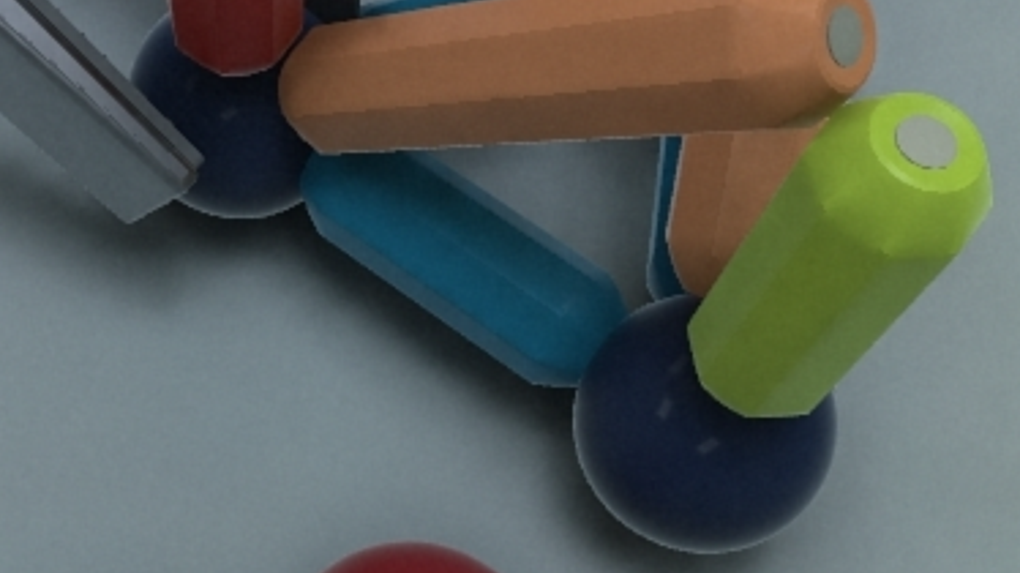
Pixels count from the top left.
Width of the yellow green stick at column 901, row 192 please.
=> Around 1.7 cm
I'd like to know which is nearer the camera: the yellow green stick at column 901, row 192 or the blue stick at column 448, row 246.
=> The yellow green stick
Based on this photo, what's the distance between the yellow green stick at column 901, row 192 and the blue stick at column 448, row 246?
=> Around 7.5 cm
